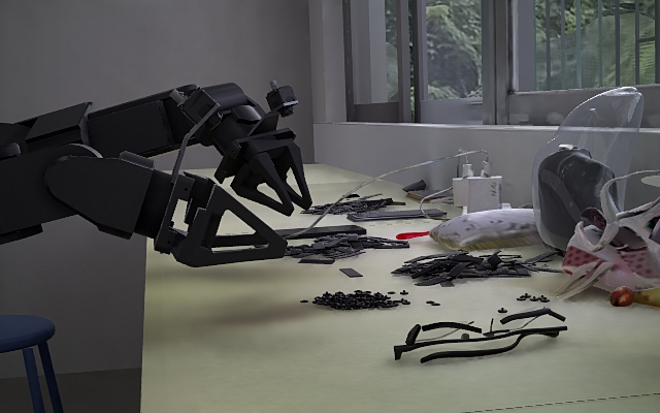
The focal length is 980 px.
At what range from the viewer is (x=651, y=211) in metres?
0.987

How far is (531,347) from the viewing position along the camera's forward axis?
29.87 inches

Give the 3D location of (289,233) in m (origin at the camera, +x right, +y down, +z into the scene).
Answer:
(-0.060, 0.040, 1.456)

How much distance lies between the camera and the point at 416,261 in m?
1.100

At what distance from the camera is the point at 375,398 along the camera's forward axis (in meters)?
0.640

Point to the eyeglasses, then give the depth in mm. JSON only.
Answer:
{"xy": [442, 330], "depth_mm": 754}

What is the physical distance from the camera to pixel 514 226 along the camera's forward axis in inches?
50.52

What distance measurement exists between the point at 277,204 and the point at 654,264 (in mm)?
455

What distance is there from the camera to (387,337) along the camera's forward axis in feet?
2.659

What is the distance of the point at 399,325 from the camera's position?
0.851 meters

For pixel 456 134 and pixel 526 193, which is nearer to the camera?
pixel 526 193

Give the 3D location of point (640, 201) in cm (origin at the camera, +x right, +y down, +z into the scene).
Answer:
(39.1, -0.6, 123.6)

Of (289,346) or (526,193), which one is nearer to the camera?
(289,346)

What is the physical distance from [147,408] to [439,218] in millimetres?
1031

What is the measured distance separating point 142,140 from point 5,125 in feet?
0.679

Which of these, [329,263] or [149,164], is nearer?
[149,164]

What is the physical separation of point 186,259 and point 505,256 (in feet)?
1.821

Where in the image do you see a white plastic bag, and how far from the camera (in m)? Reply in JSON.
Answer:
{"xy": [606, 258], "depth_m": 0.965}

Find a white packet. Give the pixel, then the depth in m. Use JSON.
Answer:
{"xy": [464, 228], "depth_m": 1.276}

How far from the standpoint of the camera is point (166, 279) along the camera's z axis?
3.741 feet
